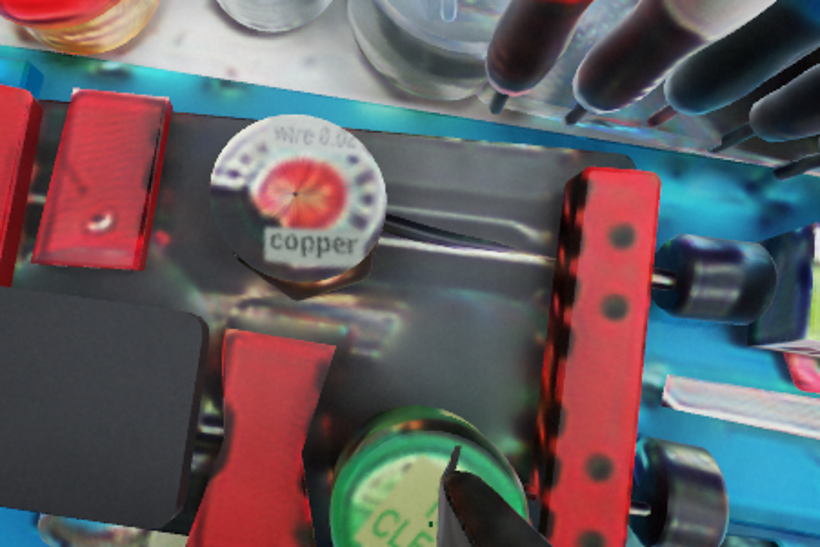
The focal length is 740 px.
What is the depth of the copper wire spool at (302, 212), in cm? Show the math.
Physical size ~ 3.2 cm
Endpoints: (270, 116), (329, 292)
Size in the image = sqrt((329 - 270)**2 + (292 - 116)**2) = 186 px
Depth = focal length * physical size / size in the image = 740 * 3.2 / 186 = 12.7 cm
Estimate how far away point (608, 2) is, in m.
0.151
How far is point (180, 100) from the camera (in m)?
0.159
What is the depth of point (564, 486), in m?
0.122
